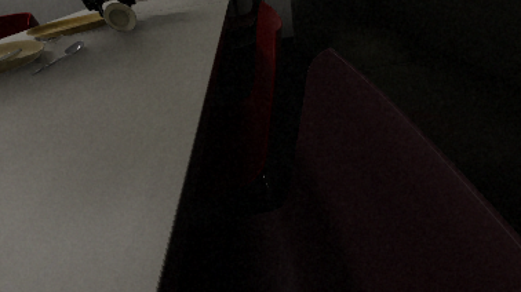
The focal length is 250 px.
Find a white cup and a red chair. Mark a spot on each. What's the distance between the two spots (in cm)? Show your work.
White cup: at (116, 18), depth: about 75.5 cm
Red chair: at (240, 149), depth: about 72.2 cm
Gap in the image plane: about 55.1 cm
Depth gap = 75.5 - 72.2 = 3.3 cm
Distance = sqrt(gap in the image plane^2 + depth gap^2) = sqrt(55.1^2 + 3.3^2) = 55.2 cm
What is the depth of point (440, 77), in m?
1.120
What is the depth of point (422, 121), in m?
0.872
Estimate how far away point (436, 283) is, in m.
0.149
